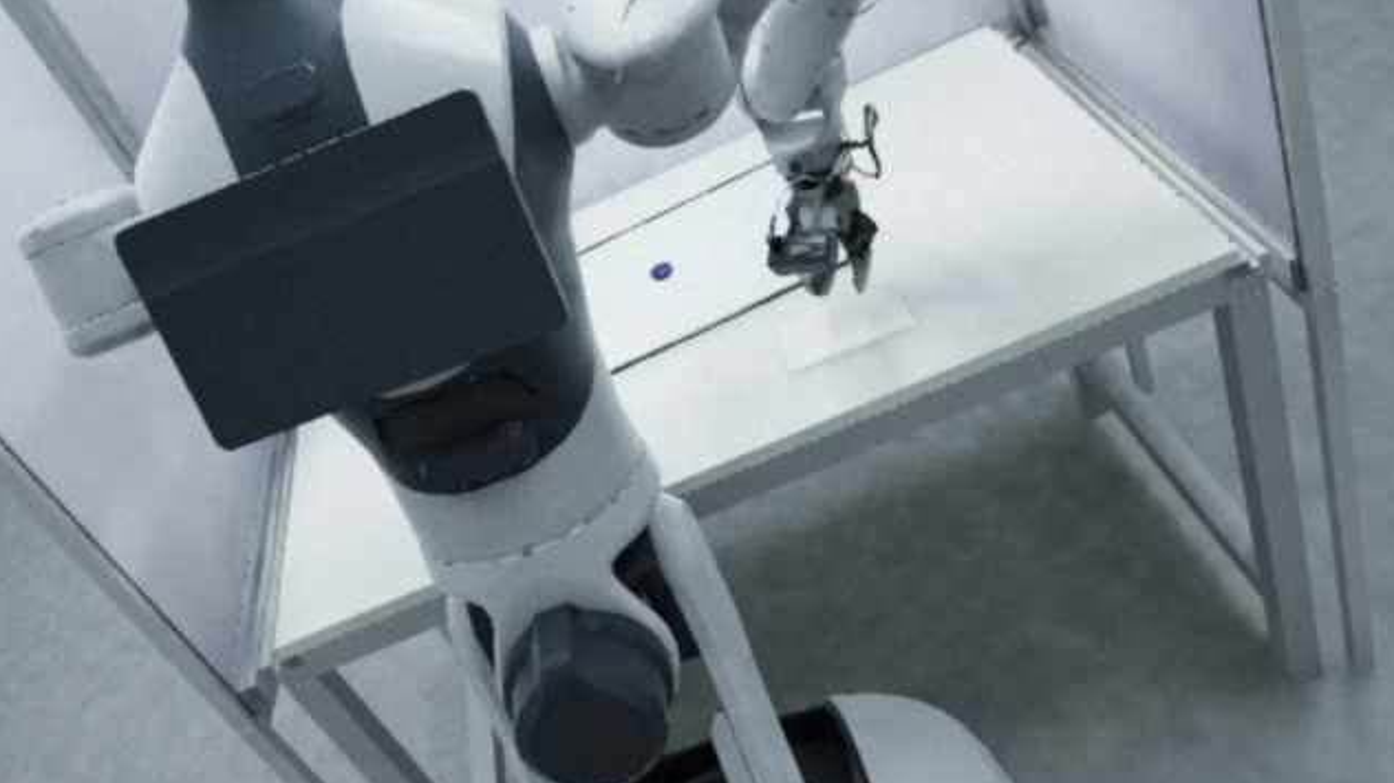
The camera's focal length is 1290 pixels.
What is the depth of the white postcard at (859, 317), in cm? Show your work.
Real size: about 14.0 cm
Edges: (783, 348), (902, 301)
Size in pixels = sqrt((902 - 783)^2 + (348 - 301)^2) = 128 px
Depth = focal length * real size / size in pixels = 1290 * 14.0 / 128 = 141.1 cm
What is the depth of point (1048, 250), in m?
1.40
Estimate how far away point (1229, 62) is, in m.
1.25
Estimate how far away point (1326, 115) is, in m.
2.50
